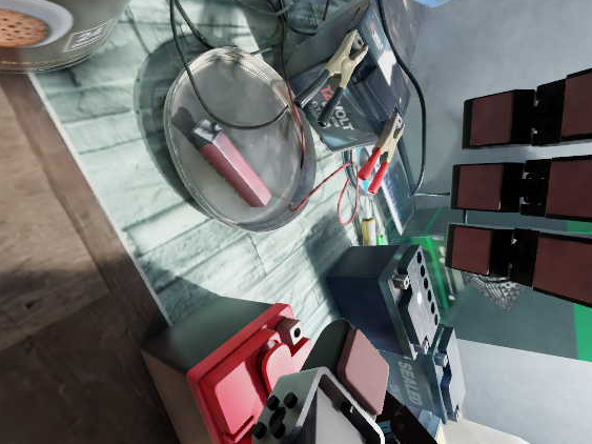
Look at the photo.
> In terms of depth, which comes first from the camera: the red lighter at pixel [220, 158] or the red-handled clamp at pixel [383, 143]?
the red lighter
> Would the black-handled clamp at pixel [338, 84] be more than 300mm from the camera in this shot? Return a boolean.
false
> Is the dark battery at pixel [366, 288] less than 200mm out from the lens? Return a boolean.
false
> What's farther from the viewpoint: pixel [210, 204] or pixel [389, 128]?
pixel [389, 128]
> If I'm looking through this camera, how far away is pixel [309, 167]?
322mm
